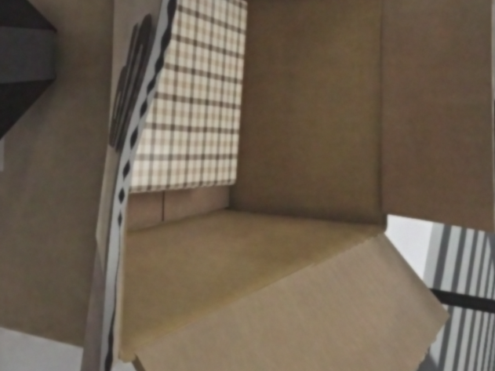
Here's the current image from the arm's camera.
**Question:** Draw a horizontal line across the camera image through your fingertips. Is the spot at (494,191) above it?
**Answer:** no

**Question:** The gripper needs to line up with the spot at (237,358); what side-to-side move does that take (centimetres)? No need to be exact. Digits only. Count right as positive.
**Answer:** +5

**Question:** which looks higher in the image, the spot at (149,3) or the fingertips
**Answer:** the spot at (149,3)

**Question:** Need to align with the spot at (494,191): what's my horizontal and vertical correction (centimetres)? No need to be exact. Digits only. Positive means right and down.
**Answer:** +16, +7

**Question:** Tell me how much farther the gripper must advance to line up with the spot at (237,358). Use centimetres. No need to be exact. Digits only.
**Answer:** 2

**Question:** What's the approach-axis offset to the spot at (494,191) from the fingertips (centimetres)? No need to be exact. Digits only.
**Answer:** 16

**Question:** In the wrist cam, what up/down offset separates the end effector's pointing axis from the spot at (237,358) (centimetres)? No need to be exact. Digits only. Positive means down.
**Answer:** +9

